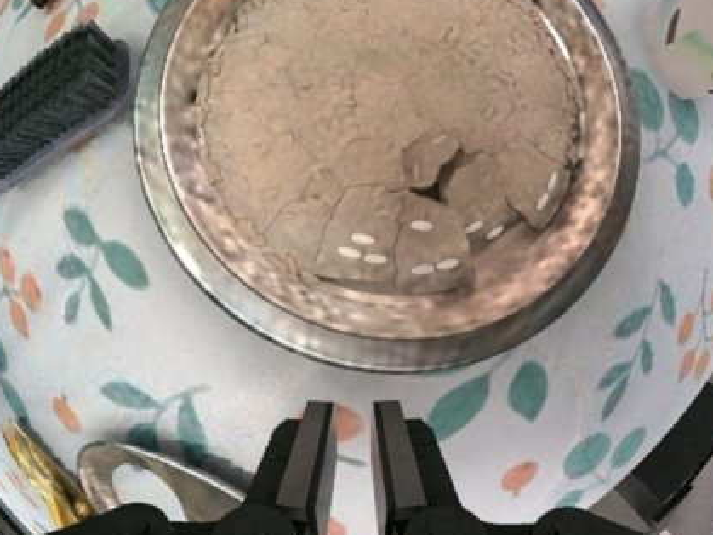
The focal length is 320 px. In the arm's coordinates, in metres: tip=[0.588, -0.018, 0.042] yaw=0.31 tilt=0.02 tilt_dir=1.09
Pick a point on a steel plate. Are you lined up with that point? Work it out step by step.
Steel plate: pixel (96, 481)
Spot straight below the gripper: (353, 378)
Error right in the picture ≈ -0.149 m
Error up in the picture ≈ -0.092 m
Picture right, in the arm's axes = (cos(yaw), sin(yaw)) = (cos(0.31), sin(0.31)) = (0.952, 0.305)
Picture up, in the arm's axes = (-sin(yaw), cos(yaw)) = (-0.305, 0.952)
Move = error right × picture right + error up × picture up = -0.149 × (0.952, 0.305) + (-0.092) × (-0.305, 0.952) = (-0.114, -0.133) m
New position = tip + move = (0.588, -0.018) + (-0.114, -0.133) = (0.474, -0.151) m
Distance to move = √((-0.114)² + (-0.133)²) = 0.175 m
Lined up (within 0.02 m)? 0.175 ≥ 0.02, so no
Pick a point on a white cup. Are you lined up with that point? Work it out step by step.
White cup: pixel (671, 43)
Spot straight below the gripper: (353, 378)
Error right in the picture ≈ 0.145 m
Error up in the picture ≈ 0.139 m
Picture right, in the arm's axes = (cos(yaw), sin(yaw)) = (cos(0.31), sin(0.31)) = (0.952, 0.305)
Picture up, in the arm's axes = (-sin(yaw), cos(yaw)) = (-0.305, 0.952)
Move = error right × picture right + error up × picture up = 0.145 × (0.952, 0.305) + 0.139 × (-0.305, 0.952) = (0.096, 0.177) m
New position = tip + move = (0.588, -0.018) + (0.096, 0.177) = (0.684, 0.159) m
Distance to move = √(0.096² + 0.177²) = 0.201 m
Lined up (within 0.02 m)? 0.201 ≥ 0.02, so no
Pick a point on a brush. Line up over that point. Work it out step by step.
Brush: pixel (9, 142)
Spot straight below the gripper: (353, 378)
Error right in the picture ≈ -0.132 m
Error up in the picture ≈ 0.087 m
Picture right, in the arm's axes = (cos(yaw), sin(yaw)) = (cos(0.31), sin(0.31)) = (0.952, 0.305)
Picture up, in the arm's axes = (-sin(yaw), cos(yaw)) = (-0.305, 0.952)
Move = error right × picture right + error up × picture up = -0.132 × (0.952, 0.305) + 0.087 × (-0.305, 0.952) = (-0.152, 0.043) m
New position = tip + move = (0.588, -0.018) + (-0.152, 0.043) = (0.436, 0.025) m
Distance to move = √((-0.152)² + 0.043²) = 0.158 m
Lined up to begin with (within 0.02 m)? 0.158 ≥ 0.02, so no
